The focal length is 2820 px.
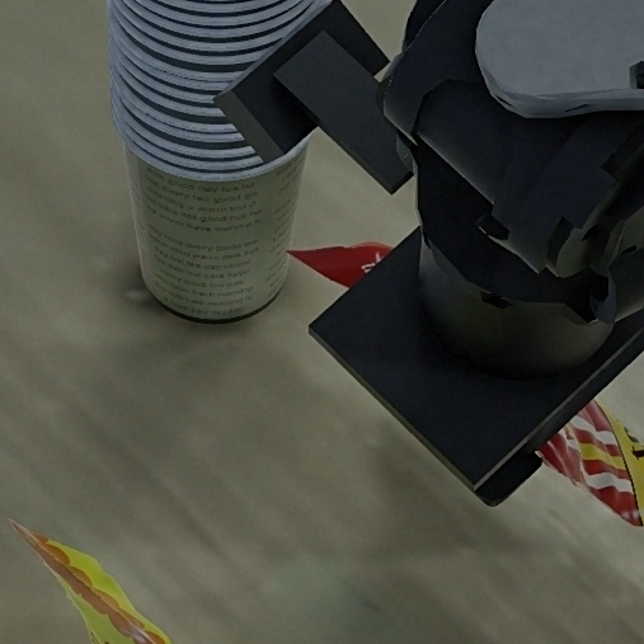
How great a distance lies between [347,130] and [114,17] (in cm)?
16.9

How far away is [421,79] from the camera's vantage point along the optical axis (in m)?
0.659

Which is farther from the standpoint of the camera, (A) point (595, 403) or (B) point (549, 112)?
(A) point (595, 403)

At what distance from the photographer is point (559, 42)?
2.068 ft

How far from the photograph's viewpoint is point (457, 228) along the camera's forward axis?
0.722 meters

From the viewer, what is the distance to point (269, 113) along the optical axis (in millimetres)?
798

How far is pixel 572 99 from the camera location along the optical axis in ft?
2.062

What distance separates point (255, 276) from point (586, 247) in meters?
0.351

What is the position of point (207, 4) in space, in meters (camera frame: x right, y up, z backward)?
(-0.036, 0.101, -0.893)

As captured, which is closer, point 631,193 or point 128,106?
point 631,193

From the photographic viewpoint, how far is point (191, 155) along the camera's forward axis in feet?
3.109

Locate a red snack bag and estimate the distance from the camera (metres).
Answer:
(619, 474), 0.880 metres

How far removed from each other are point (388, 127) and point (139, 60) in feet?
0.527

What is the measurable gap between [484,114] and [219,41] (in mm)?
265

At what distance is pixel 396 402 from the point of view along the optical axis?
77.4cm

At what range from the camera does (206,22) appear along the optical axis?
89.7 centimetres

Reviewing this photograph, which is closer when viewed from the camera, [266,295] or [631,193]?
[631,193]

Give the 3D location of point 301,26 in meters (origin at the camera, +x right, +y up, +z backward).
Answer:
(-0.006, 0.085, -0.809)
